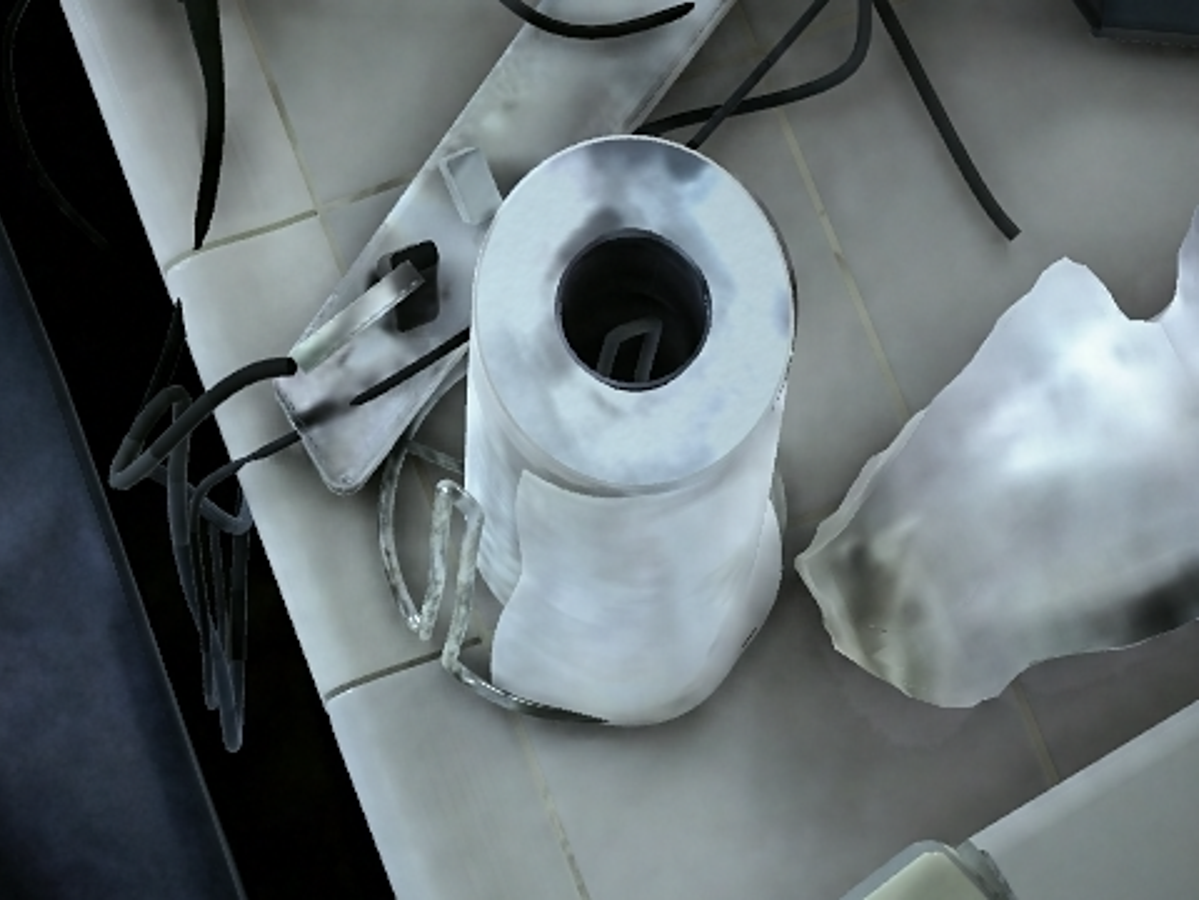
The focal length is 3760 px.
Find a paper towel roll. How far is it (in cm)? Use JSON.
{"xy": [633, 603], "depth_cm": 106.9}
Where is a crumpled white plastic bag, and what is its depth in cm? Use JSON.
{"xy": [1100, 543], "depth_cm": 117.4}
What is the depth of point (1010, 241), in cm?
124.0
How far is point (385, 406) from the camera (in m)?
1.21
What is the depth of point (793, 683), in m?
1.22
